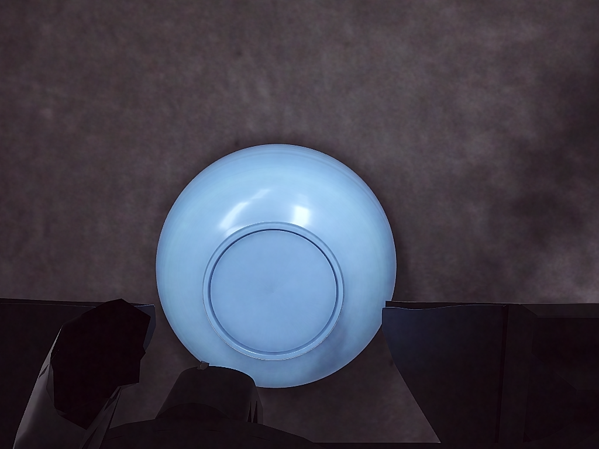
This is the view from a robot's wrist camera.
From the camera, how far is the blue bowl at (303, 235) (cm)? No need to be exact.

17 cm

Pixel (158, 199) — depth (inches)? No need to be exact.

9 in

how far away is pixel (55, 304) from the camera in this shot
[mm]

92 mm

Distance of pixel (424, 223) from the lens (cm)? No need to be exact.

23 cm

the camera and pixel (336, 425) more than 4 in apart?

yes

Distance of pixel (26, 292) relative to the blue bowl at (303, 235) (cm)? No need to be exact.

18 cm

